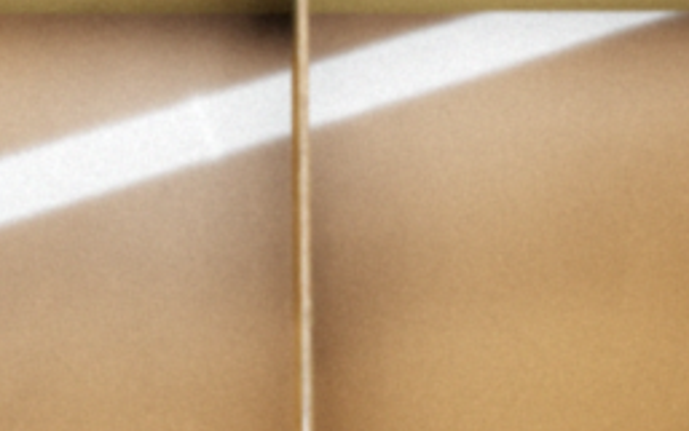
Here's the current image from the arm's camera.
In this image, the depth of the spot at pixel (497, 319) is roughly 24.7 centimetres.
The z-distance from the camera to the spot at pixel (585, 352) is 24.7 centimetres.
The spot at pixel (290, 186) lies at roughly 25.0 centimetres from the camera.
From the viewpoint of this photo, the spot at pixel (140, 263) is 24.5 centimetres away.
